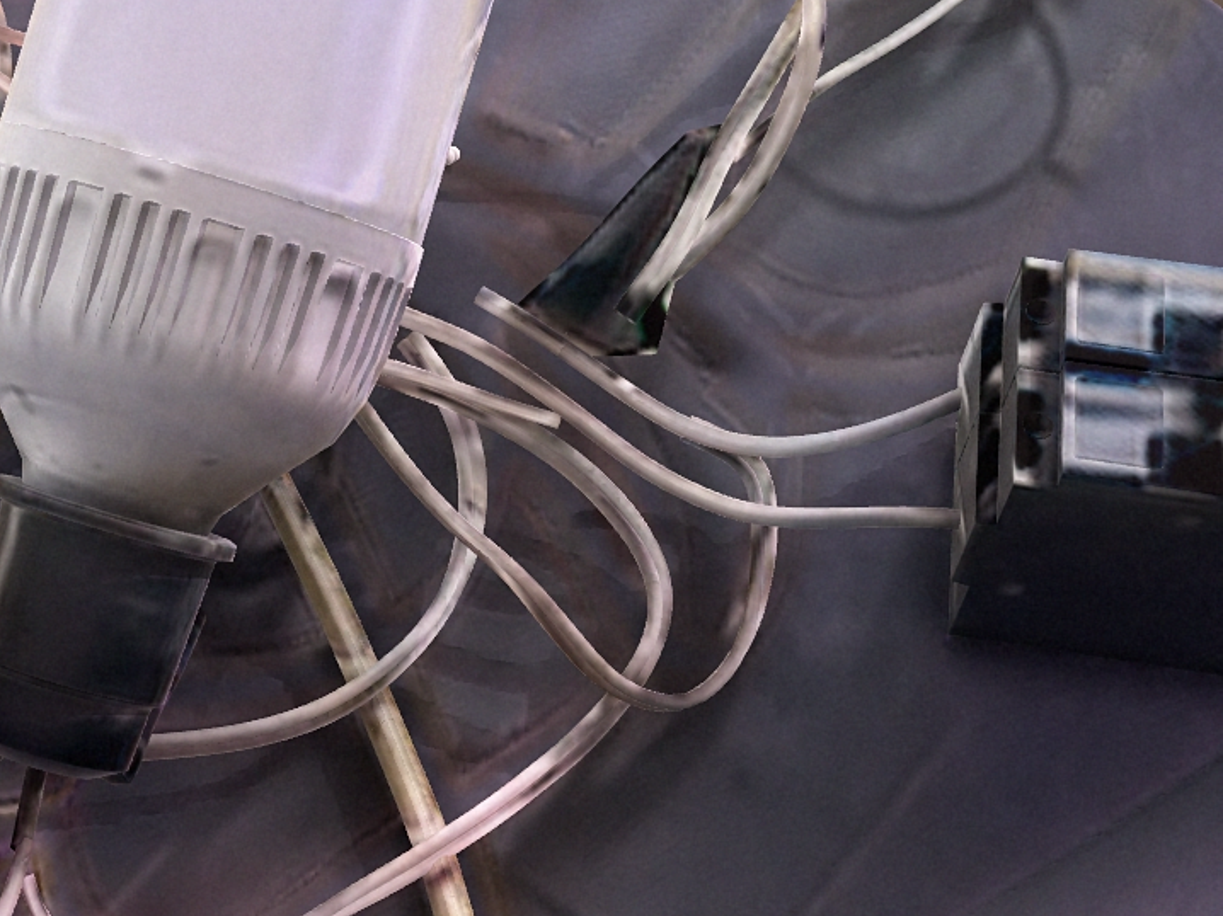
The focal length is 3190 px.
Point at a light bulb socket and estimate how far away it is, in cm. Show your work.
Position in the image: (97, 652)
Endpoints: (38, 769), (113, 512)
Apparent span = √((113 - 38)² + (769 - 512)²) = 268 px
Actual span ≈ 5.0 cm
Distance from the camera = focal length · actual span / apparent span = 3190 · 5.0 / 268 = 59.5 cm
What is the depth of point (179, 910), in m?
0.61
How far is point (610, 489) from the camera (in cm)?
65.6
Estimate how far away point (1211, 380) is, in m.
0.61
